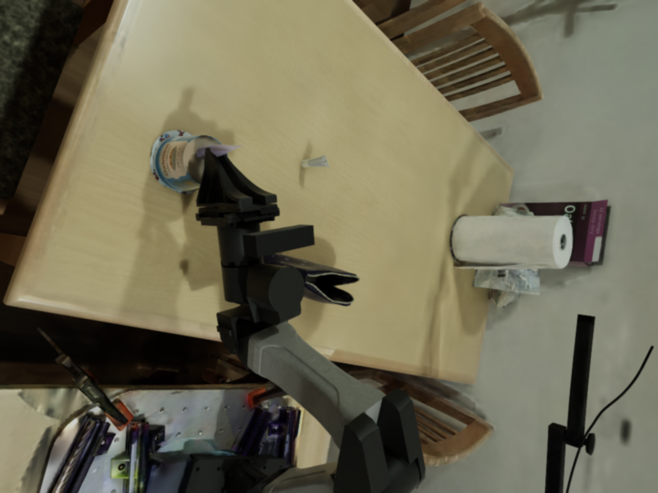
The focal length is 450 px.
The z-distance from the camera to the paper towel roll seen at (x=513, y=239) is 1.16 m.
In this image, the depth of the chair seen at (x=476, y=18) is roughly 1.18 m.
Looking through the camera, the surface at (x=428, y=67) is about 1.44 m away.
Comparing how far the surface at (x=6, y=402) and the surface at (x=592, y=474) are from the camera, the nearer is the surface at (x=6, y=402).
